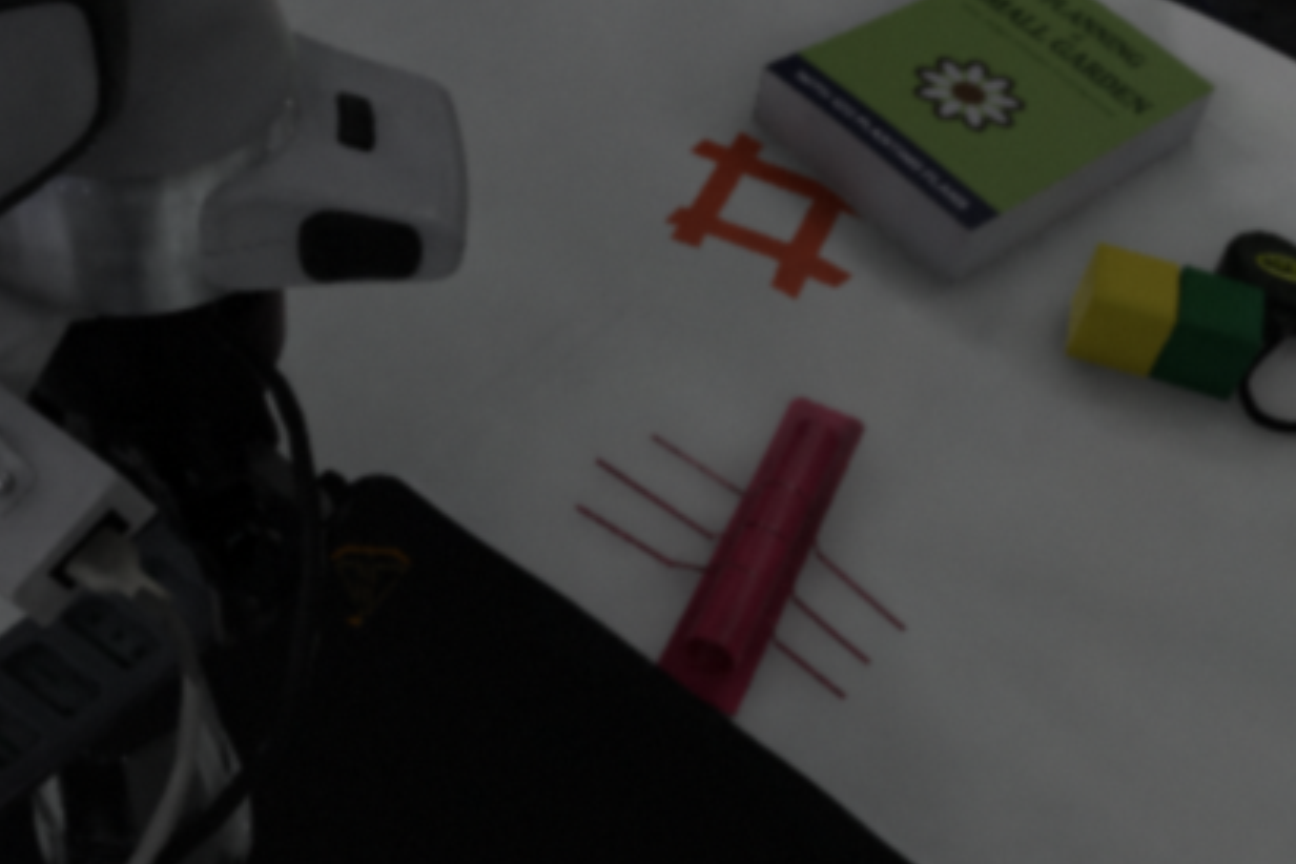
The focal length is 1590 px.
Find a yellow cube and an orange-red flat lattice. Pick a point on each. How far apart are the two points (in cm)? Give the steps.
Yellow cube: at (1120, 320), depth: about 90.2 cm
Orange-red flat lattice: at (711, 203), depth: about 95.8 cm
Difference in the image plane: about 24.8 cm
Depth difference = 95.8 - 90.2 = 5.6 cm
Total distance = sqrt(difference in the image plane^2 + depth difference^2) = sqrt(24.8^2 + 5.6^2) = 25.4 cm
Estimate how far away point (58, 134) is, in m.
0.32
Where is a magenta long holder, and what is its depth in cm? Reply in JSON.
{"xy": [793, 506], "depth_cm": 78.5}
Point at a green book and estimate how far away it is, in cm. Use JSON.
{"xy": [947, 171], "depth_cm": 94.6}
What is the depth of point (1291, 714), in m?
0.80
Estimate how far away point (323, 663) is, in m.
0.71
